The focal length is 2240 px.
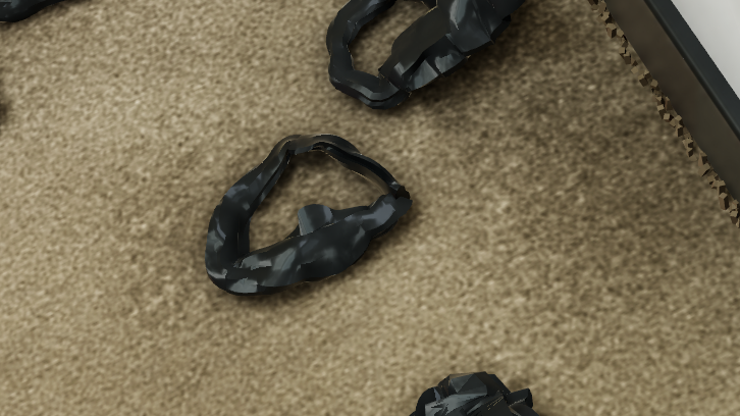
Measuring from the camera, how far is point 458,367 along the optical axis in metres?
0.68

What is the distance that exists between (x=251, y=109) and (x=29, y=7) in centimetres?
9.7

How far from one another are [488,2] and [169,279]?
135mm

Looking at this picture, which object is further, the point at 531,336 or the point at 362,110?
the point at 362,110

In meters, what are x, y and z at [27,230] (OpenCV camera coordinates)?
(-0.113, 0.008, 0.736)

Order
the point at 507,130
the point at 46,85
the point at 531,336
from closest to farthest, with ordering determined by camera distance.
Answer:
the point at 531,336 → the point at 507,130 → the point at 46,85

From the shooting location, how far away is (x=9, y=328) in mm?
716

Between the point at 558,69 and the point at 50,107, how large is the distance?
0.570ft

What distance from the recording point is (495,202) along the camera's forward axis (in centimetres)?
70.5

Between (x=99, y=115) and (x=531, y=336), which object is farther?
(x=99, y=115)

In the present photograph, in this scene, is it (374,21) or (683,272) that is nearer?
(683,272)

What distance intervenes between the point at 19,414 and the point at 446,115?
0.17 metres

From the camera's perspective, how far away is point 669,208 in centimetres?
69.0

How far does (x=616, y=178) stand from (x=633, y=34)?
4.9cm

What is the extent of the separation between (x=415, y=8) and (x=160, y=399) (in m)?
0.16

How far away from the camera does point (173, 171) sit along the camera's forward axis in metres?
0.74

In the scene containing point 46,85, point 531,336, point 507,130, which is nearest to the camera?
point 531,336

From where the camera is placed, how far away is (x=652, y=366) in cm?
66.1

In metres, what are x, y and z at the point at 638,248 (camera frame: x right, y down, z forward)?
(0.082, 0.012, 0.685)

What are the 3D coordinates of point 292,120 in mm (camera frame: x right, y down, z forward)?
(-26, -29, 739)

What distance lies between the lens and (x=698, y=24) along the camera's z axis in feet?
2.15

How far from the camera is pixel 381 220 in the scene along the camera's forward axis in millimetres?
699

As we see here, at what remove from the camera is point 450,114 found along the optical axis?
0.73m
